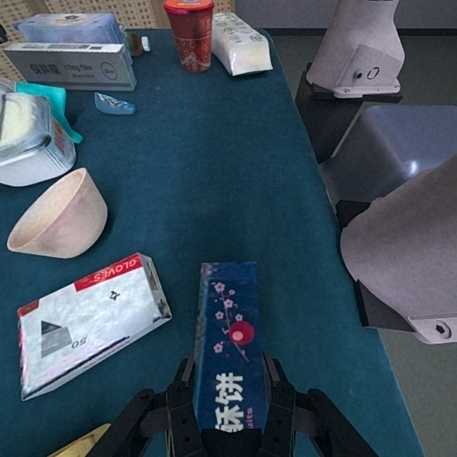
To get the tool pointing straight at the white plastic tub at pixel [23, 166], which way do I go and by how much, in cm? left 30.6, then up 21.9
Tell me the gap between the fingertips and the beige bowl at pixel [46, 233]. Measure in cm. Digits only. 21.1
How much more must the gripper move forward for its fingers to be level with the white plastic tub at pixel [23, 166], in cm? Digits only. 9.7
